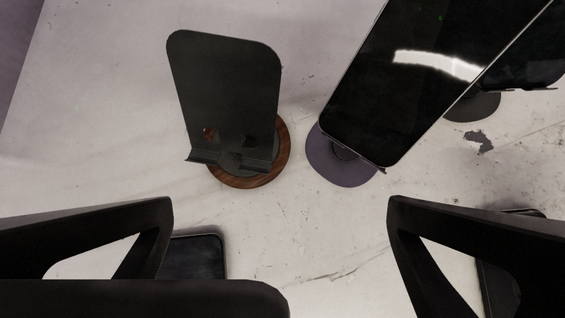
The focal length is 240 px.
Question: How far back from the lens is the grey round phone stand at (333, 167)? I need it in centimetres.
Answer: It's roughly 25.5cm from the lens.

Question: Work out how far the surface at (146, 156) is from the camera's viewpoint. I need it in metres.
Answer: About 0.258m.

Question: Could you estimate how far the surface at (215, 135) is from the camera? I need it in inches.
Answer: 9.9in.

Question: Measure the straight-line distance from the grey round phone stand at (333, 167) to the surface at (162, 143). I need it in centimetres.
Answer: Close to 18.7cm.

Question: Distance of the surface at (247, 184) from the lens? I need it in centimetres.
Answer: It's 24.6cm away.

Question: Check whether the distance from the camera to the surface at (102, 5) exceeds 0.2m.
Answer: Yes.

